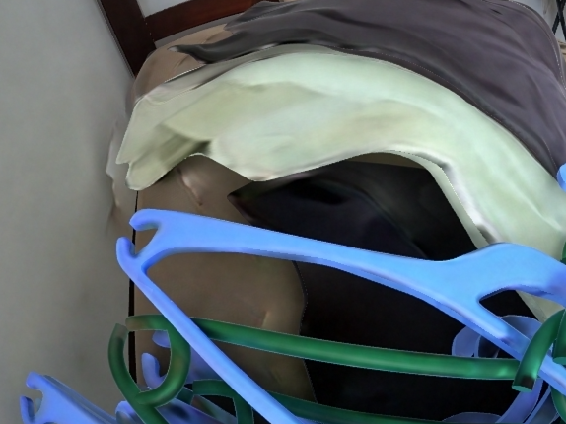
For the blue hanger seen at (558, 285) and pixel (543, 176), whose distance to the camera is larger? pixel (543, 176)
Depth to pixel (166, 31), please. 55.7 centimetres
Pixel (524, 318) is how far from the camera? 9.5 centimetres
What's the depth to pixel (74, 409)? 9.4 centimetres
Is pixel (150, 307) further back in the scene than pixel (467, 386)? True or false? true
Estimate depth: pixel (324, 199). 17.8 centimetres
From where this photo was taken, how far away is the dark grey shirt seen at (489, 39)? 15.1 centimetres
